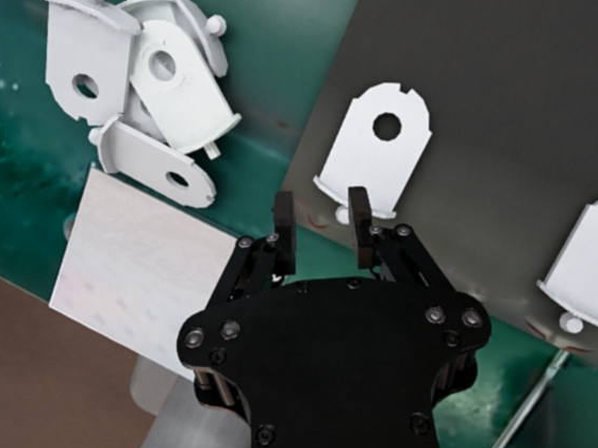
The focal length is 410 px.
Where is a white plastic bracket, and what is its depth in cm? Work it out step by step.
Pixel: (126, 148)
Endpoints: (91, 129), (209, 204)
Apparent size = sqrt((209 - 91)**2 + (204 - 129)**2) = 140 px
True size ~ 9.7 cm
Distance = focal length * true size / apparent size = 410 * 9.7 / 140 = 28.4 cm
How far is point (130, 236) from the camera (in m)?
0.324
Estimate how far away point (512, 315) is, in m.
0.283
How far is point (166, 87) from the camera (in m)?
0.270
